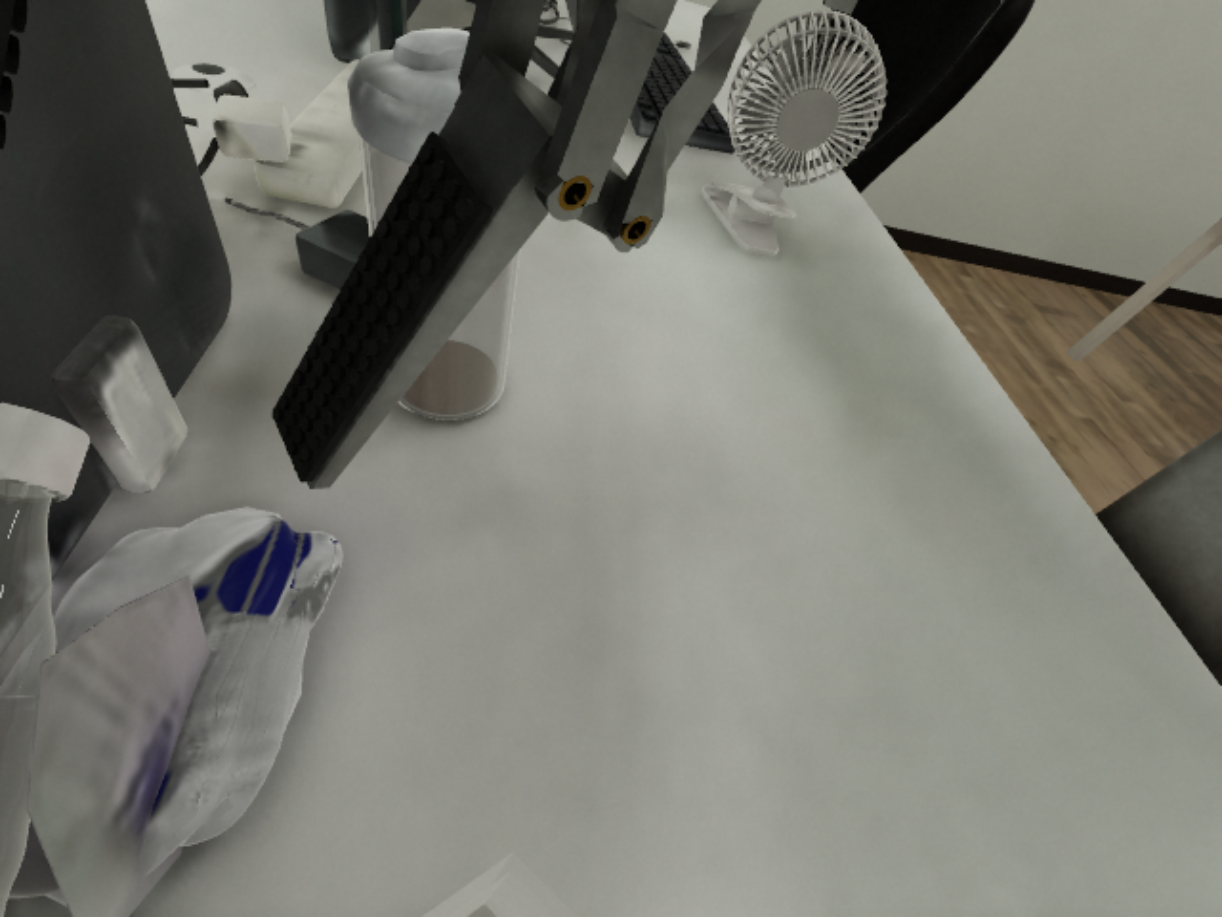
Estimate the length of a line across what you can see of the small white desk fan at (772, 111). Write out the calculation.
Actual size ~ 13.2 cm
Endpoints: (733, 79), (841, 169)
Apparent size = sqrt((841 - 733)**2 + (169 - 79)**2) = 141 px
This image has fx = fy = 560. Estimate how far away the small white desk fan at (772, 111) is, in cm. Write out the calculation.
Depth = focal length * actual size / apparent size = 560 * 13.2 / 141 = 52.4 cm
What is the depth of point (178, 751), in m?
0.169
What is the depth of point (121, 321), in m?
0.229
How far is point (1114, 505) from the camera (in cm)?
43.3
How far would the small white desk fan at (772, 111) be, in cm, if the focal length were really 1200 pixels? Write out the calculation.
Depth = focal length * actual size / apparent size = 1200 * 13.2 / 141 = 112.3 cm
